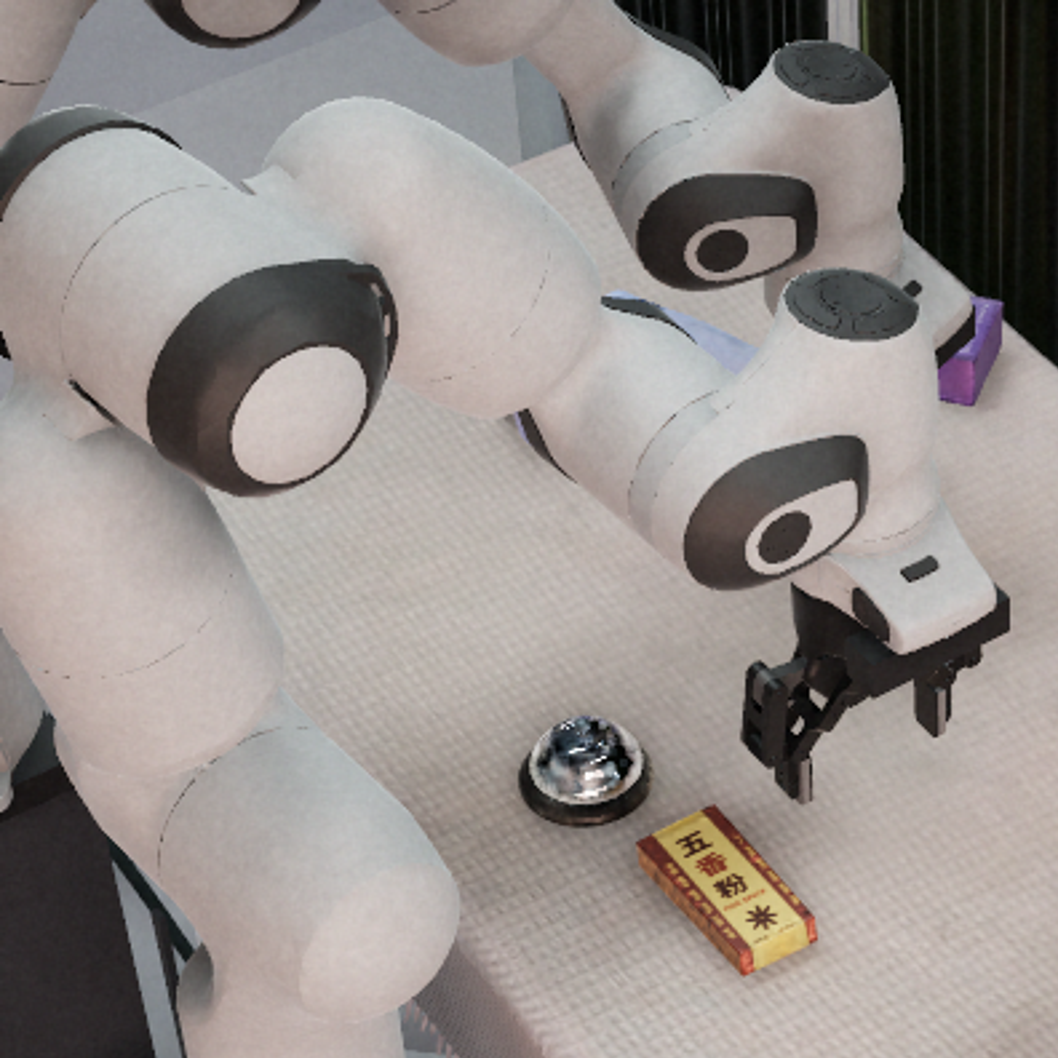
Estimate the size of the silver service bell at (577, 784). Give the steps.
Physical span ≈ 7.4 cm
Edges: (545, 817), (630, 732)
Span in pixels = √((630 - 545)² + (817 - 732)²) = 120 px
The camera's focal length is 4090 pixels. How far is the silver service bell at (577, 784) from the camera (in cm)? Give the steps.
Depth = focal length · physical span / span in pixels = 4090 · 7.4 / 120 = 252.2 cm
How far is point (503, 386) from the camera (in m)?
1.88
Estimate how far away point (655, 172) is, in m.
2.44
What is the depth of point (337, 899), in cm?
191.8
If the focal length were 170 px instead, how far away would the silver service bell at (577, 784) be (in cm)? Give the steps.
Depth = focal length · physical span / span in pixels = 170 · 7.4 / 120 = 10.5 cm
